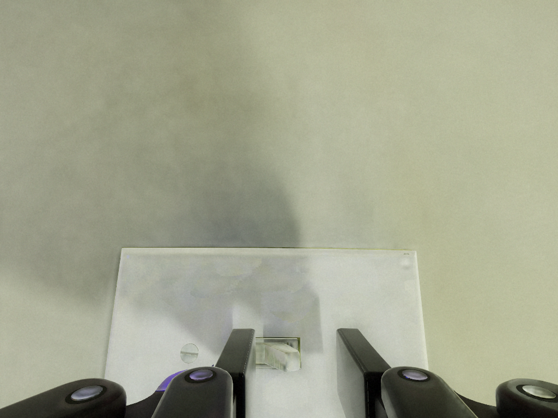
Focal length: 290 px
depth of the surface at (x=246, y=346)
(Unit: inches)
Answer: 3.2 inches
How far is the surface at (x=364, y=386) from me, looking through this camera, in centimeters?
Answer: 6.4 centimeters
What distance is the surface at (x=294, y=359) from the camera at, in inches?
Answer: 4.0 inches
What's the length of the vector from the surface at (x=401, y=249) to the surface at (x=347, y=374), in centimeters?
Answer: 6.3 centimeters
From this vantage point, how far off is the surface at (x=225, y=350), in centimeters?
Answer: 7.8 centimeters
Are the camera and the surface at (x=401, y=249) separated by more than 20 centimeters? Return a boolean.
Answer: False
